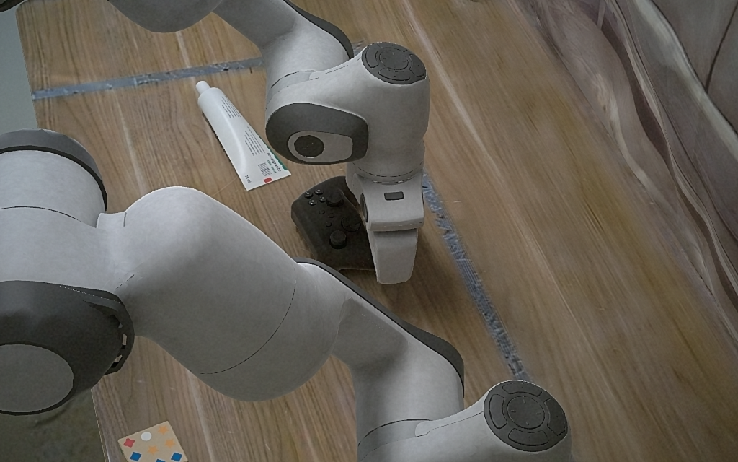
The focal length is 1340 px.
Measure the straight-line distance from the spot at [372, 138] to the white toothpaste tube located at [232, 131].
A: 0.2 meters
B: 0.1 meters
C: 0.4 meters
C: 0.4 meters
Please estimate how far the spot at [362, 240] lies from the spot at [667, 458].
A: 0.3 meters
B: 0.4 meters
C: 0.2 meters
B: 0.4 meters
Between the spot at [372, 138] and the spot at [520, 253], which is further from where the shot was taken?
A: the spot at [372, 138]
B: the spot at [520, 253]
B: the spot at [520, 253]
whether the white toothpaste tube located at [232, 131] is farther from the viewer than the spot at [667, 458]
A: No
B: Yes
B: Yes
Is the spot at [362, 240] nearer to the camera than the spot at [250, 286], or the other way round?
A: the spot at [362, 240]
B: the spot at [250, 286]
B: the spot at [250, 286]
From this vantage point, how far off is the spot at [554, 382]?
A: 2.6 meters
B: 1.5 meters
B: 1.5 meters
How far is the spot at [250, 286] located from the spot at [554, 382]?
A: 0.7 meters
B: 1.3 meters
A: 0.7 meters
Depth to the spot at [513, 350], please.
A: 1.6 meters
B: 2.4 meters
A: 1.6 meters
